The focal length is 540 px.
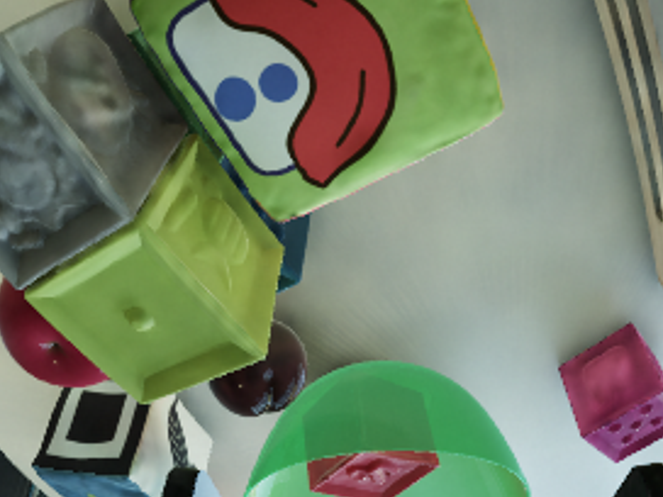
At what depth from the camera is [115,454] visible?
26.9cm

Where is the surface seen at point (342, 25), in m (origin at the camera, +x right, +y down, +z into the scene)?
(0.002, -0.053, 0.121)

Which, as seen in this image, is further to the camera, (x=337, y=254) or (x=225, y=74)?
(x=337, y=254)

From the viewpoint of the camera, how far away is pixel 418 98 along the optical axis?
0.13 meters

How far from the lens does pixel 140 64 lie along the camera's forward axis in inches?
5.99

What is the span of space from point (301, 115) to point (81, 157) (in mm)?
57

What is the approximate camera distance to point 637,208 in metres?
0.24

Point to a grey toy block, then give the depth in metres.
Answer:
(67,88), 0.119 metres

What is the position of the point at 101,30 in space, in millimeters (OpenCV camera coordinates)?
(-71, -63, 142)

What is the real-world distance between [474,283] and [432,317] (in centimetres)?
3.1

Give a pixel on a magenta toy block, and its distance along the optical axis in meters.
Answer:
[622, 366], 0.272 meters

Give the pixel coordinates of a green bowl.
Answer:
(374,420)

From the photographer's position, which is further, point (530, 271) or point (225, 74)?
point (530, 271)

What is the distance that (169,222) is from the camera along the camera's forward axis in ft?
0.46

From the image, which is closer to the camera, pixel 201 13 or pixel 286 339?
pixel 201 13

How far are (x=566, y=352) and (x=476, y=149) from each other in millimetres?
154

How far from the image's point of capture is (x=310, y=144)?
0.14 m

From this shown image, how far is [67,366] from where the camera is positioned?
224mm

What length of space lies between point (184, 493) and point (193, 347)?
6.3 centimetres

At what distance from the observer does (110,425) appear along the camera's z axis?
290 mm
